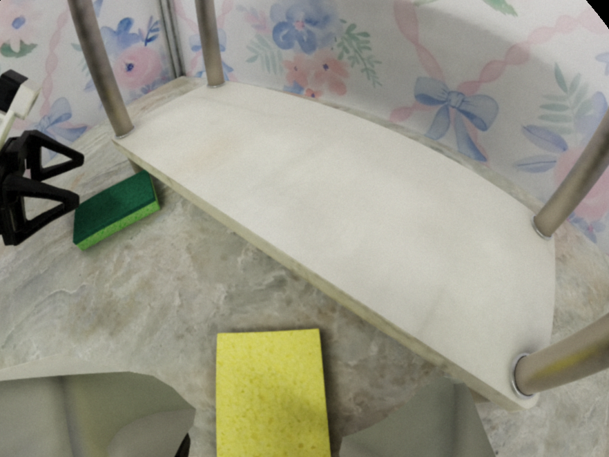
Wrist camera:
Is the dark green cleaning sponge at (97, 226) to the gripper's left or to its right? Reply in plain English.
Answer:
Measured against the claw, the dark green cleaning sponge at (97, 226) lies left.
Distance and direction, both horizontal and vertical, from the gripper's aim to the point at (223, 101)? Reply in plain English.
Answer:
For a straight-on approach to the point at (223, 101), shift the end effector 8.6cm to the left and 19.0cm up.
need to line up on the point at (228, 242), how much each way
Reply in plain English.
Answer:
The end effector points straight at the point at (228, 242) after shifting 5.9cm to the left and 3.1cm up.
